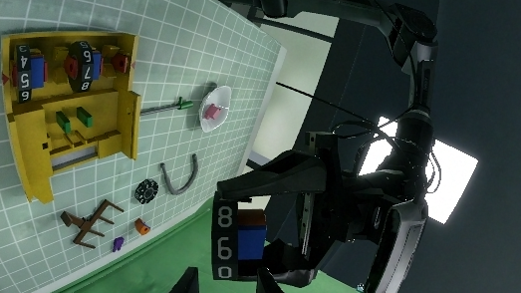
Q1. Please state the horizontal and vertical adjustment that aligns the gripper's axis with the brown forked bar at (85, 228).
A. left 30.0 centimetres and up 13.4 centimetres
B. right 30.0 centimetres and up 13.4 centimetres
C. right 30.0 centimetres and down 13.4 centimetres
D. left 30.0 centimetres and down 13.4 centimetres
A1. D. left 30.0 centimetres and down 13.4 centimetres

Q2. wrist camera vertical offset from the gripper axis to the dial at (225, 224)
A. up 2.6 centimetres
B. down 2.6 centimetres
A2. A. up 2.6 centimetres

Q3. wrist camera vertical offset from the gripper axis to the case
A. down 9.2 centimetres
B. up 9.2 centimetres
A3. B. up 9.2 centimetres

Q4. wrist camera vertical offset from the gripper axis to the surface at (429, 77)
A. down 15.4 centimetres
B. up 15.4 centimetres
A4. B. up 15.4 centimetres

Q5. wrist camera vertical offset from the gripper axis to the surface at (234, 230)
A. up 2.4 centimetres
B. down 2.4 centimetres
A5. A. up 2.4 centimetres

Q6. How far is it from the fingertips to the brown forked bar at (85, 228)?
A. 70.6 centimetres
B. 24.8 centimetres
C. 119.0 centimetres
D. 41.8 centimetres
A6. D. 41.8 centimetres

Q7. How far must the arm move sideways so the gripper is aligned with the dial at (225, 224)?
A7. Left 0.2 centimetres

